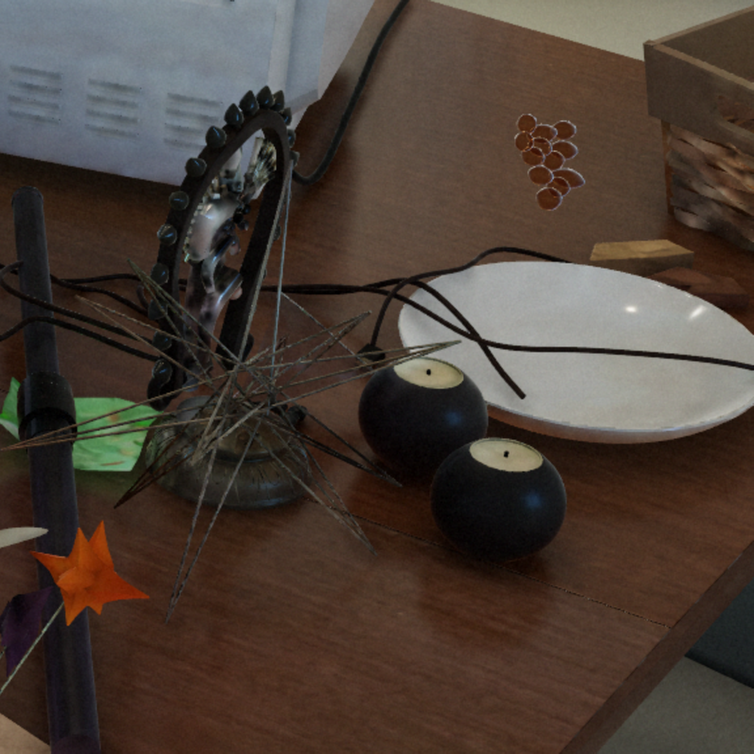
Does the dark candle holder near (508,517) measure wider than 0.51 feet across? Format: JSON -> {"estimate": false}
